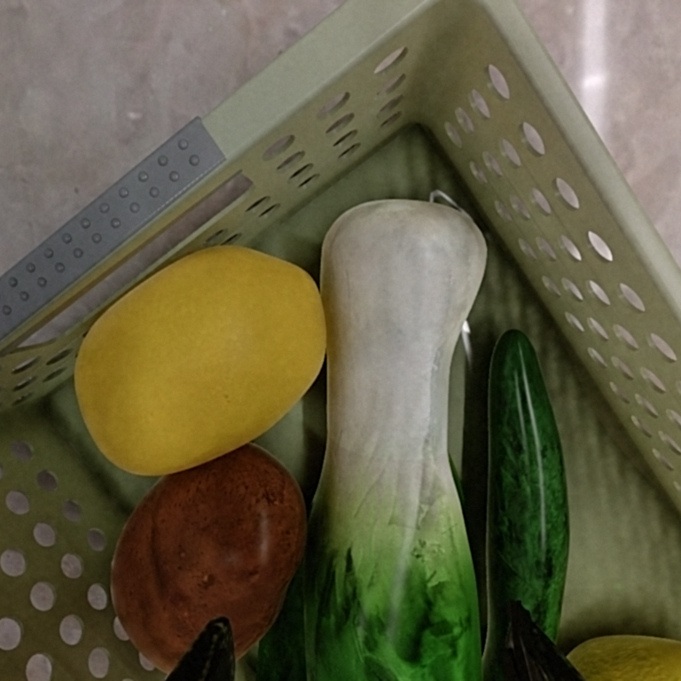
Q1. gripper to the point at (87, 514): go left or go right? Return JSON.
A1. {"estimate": "left"}

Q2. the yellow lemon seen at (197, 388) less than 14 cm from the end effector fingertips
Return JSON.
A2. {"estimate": true}

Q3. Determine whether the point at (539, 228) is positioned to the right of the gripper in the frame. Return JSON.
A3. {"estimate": true}

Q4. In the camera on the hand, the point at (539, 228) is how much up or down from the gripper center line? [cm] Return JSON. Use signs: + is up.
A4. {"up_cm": 6.1}

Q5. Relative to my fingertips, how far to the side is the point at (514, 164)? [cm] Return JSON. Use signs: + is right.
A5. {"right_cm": 4.0}

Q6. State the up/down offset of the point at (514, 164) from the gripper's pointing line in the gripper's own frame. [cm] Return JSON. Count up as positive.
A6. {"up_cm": 7.9}

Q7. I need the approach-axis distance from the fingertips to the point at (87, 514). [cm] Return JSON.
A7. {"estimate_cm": 9.0}

